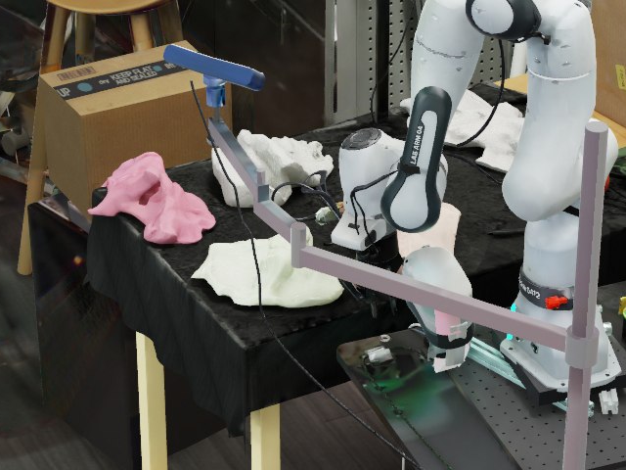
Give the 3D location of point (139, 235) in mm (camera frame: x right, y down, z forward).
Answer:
(-318, 1, 4827)

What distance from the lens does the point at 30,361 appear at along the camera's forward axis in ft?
19.792

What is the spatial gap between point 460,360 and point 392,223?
0.272 m

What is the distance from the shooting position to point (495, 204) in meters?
4.918

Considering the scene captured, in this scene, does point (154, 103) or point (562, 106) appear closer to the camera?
point (562, 106)

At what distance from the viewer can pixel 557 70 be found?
4170mm

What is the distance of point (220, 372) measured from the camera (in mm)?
4605

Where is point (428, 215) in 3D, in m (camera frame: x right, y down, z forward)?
(0.189, -0.031, 4.307)

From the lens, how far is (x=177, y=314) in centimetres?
472.1

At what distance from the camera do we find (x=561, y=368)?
14.319ft

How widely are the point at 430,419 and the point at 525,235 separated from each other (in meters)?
0.345

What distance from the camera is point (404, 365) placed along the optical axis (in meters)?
4.530

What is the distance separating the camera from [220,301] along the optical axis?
464.0 centimetres

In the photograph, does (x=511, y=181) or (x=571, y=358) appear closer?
(x=571, y=358)

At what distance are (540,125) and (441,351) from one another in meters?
0.506

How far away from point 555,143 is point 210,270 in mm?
753

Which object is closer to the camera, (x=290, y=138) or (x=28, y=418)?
(x=290, y=138)
